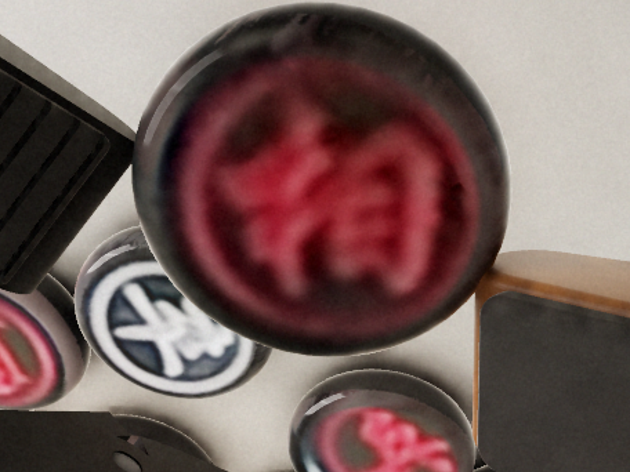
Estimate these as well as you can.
Let me know the depth of the surface at (270, 32). [cm]
Answer: 8.5
What's the range from the camera to the surface at (102, 316) (cm)?
Answer: 17.9
Looking at this photo, what's the depth of the surface at (293, 193) (cm)?
Answer: 9.2
Need to know the nearer one: the surface at (394, 381) or the surface at (196, 246).
Answer: surface at (196, 246)
Please tell me the depth of the surface at (470, 170) as seen from the camera. [cm]
Answer: 8.8
Estimate the real-world distance between the surface at (394, 381) and the surface at (470, 170). [cm]
Answer: 10.1
In three-dimensional space, how far apart are the surface at (270, 32) and the surface at (102, 316) (cm)?
Answer: 11.0
How much distance lies between the surface at (293, 193) and the surface at (452, 123), point to point (cm)?
Answer: 2.0
